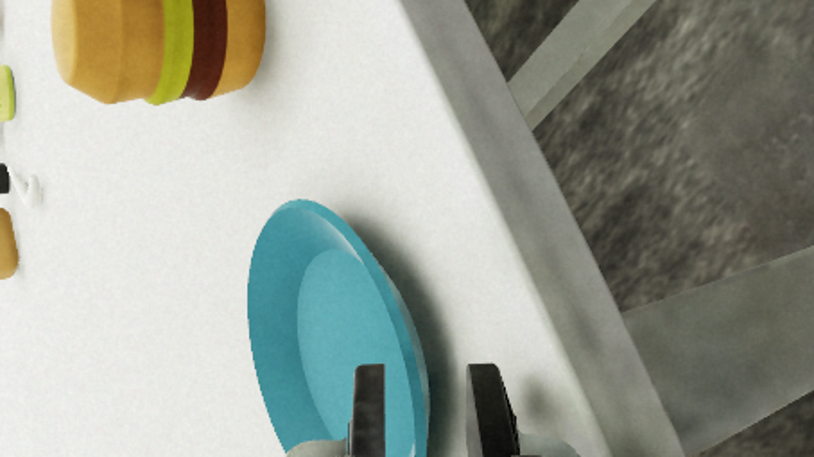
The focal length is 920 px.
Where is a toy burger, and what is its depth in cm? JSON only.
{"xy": [176, 24], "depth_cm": 26.2}
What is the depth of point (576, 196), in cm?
131.9
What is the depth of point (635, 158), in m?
1.212
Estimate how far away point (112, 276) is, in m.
0.483
